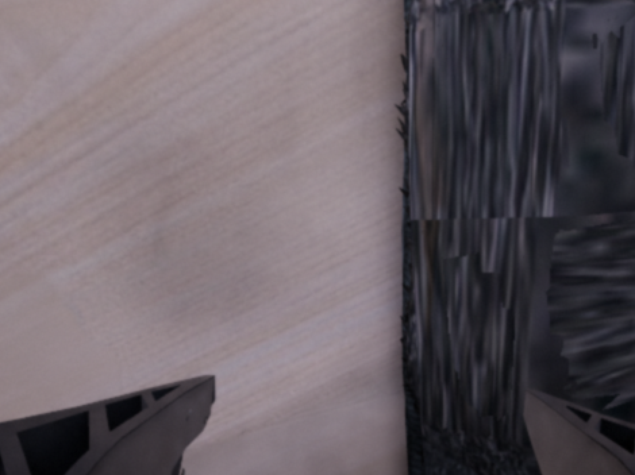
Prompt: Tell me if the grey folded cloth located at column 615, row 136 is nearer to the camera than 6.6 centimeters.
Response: no

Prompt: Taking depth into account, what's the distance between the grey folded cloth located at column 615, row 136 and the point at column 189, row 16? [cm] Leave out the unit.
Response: 9.8

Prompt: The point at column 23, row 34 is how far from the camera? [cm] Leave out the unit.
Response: 16.0

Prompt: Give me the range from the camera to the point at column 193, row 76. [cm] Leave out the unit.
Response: 16.1

